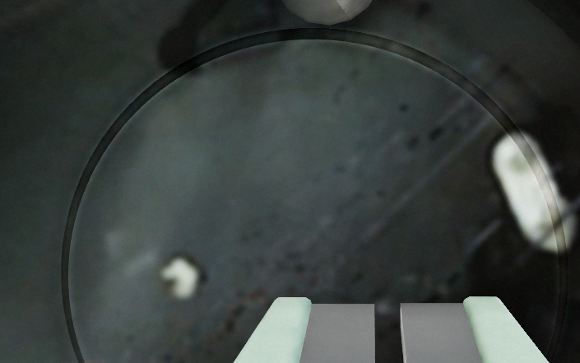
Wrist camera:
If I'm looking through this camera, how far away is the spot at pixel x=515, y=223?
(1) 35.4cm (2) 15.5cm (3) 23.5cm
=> 2
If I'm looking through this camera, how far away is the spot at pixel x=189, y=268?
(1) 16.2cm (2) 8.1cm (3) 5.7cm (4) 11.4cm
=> 1
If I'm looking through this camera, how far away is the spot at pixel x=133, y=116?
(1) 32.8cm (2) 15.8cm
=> 2
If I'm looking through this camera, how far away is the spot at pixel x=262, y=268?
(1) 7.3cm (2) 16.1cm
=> 2
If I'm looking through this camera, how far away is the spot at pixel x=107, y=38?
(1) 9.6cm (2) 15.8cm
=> 2
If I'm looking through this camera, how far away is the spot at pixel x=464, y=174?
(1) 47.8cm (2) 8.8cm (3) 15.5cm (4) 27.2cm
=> 3
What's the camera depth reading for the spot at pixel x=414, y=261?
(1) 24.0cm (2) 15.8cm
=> 2
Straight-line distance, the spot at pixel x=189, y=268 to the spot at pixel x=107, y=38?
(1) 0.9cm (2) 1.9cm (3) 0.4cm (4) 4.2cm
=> 4
